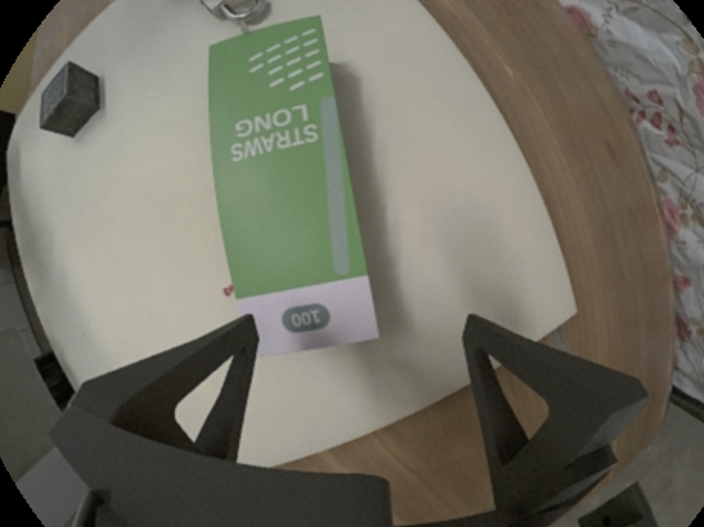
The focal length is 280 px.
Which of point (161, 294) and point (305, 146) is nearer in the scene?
point (305, 146)

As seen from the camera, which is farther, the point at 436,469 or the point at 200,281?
the point at 436,469

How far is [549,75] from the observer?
0.635 ft

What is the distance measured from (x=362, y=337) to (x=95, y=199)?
0.284 m

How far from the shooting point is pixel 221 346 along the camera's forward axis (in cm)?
8.2

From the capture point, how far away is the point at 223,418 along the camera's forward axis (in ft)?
0.275

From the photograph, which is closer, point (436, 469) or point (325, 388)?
point (325, 388)

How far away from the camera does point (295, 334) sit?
0.147m

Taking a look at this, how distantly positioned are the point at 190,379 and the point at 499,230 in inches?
8.39

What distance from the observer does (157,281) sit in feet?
0.666

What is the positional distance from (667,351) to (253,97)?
0.616m

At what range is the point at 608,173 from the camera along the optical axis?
0.204 m

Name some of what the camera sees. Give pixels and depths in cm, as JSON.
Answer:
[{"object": "dark grey block", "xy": [91, 108], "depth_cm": 17.5}]

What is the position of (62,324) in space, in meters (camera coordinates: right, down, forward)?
(-0.355, 0.068, 0.209)

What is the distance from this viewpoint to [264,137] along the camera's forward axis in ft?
0.445

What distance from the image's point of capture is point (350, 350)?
208 mm

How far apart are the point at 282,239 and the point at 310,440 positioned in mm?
187

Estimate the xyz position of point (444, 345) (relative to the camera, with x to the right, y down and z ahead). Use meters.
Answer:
(0.072, 0.064, 0.207)
